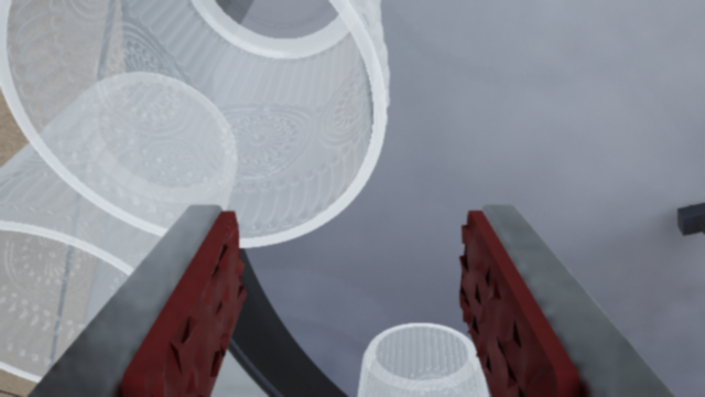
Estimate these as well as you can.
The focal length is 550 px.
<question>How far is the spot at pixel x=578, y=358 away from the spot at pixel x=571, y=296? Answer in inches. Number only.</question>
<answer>0.4</answer>
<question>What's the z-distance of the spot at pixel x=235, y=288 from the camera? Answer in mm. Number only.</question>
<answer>83</answer>
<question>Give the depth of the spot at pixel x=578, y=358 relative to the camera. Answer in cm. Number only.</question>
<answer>4.9</answer>
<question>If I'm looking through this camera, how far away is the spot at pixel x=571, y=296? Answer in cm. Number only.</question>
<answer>5.9</answer>
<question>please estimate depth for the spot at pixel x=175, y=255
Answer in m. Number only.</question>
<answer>0.068</answer>
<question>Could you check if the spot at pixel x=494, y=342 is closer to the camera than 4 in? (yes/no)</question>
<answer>yes</answer>
